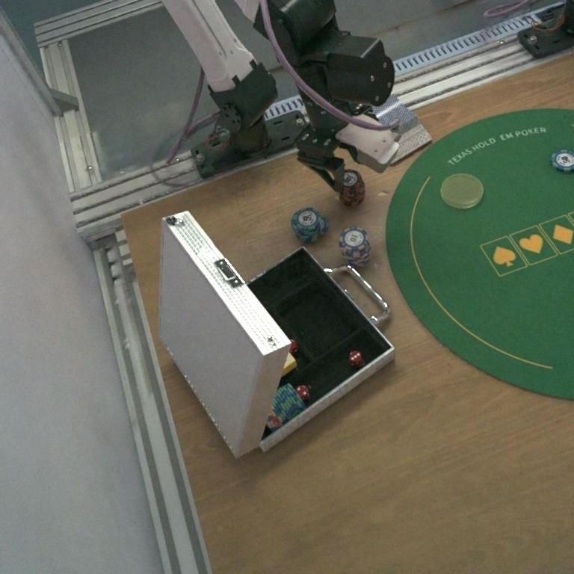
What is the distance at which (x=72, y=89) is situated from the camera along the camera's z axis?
111.1cm

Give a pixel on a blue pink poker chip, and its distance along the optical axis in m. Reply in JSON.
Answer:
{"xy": [360, 238], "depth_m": 0.795}

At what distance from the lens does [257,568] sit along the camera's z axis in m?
0.64

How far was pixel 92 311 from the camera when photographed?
82.2 cm

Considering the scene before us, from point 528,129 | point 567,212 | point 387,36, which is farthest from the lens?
point 387,36

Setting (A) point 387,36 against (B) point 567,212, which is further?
(A) point 387,36

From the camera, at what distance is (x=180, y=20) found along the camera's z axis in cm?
77.4

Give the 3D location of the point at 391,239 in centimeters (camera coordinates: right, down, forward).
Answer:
(15.2, -6.9, 83.1)

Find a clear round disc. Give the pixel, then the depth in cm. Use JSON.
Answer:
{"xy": [463, 197], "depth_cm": 84.0}

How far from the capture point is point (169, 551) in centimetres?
69.7

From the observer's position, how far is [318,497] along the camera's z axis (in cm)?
66.7

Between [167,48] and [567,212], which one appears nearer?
[567,212]

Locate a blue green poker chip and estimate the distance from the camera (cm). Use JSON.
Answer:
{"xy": [308, 223], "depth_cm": 82.8}

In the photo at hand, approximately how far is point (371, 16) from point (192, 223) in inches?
28.54

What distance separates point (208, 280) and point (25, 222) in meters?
0.28

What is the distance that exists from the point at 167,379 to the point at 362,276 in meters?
0.30

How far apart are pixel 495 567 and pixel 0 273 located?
59.1cm

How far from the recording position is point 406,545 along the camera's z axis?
0.63 meters

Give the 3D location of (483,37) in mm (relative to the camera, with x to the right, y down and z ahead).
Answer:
(366, -463, 1061)

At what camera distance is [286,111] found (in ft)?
3.29
